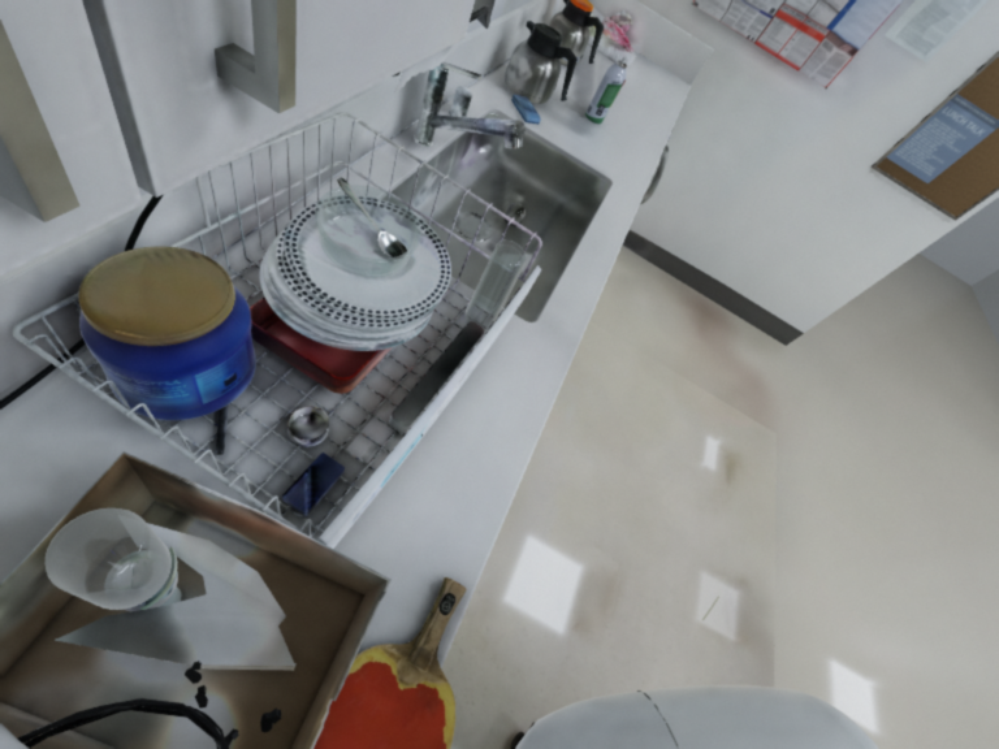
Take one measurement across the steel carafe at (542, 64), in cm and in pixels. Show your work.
Actual size ≈ 19.3 cm
Edge pixels: (512, 53), (572, 76)
Apparent size = √((572 - 512)² + (76 - 53)²) = 64 px
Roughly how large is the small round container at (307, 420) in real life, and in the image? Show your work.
Actual size ≈ 5.9 cm
Edge pixels: (308, 405), (308, 446)
Apparent size = 446 - 405 = 41 px
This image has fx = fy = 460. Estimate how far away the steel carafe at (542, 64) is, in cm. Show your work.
Depth = focal length × actual size / apparent size = 460 × 19.3 / 64 = 138.7 cm
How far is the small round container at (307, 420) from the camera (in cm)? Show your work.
Depth = focal length × actual size / apparent size = 460 × 5.9 / 41 = 66.2 cm
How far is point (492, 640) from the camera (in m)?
1.390
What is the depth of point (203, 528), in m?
0.549
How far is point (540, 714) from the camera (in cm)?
133.1
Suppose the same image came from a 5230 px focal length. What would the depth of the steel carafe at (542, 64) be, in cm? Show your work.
Depth = focal length × actual size / apparent size = 5230 × 19.3 / 64 = 1577.2 cm
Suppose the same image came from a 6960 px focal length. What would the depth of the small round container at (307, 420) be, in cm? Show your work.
Depth = focal length × actual size / apparent size = 6960 × 5.9 / 41 = 1001.6 cm
